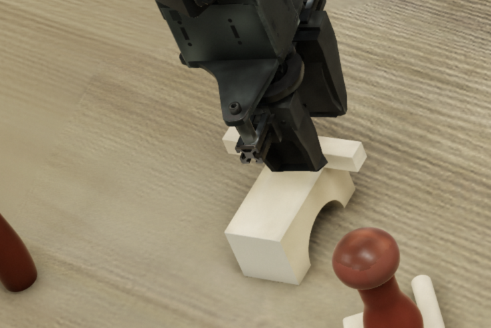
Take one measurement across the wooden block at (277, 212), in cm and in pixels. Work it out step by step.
Physical span: about 3.4 cm
Edges: (247, 194), (310, 232)
Span in pixels = sqrt((310 - 247)^2 + (232 - 194)^2) = 74 px
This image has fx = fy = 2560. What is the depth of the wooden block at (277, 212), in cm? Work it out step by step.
Distance = focal length * physical span / span in pixels = 2560 * 3.4 / 74 = 117.6 cm
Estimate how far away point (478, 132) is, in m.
1.177
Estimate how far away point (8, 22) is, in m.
1.361
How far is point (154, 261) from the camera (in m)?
1.188
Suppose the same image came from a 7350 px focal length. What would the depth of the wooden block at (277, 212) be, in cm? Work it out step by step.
Distance = focal length * physical span / span in pixels = 7350 * 3.4 / 74 = 337.7 cm
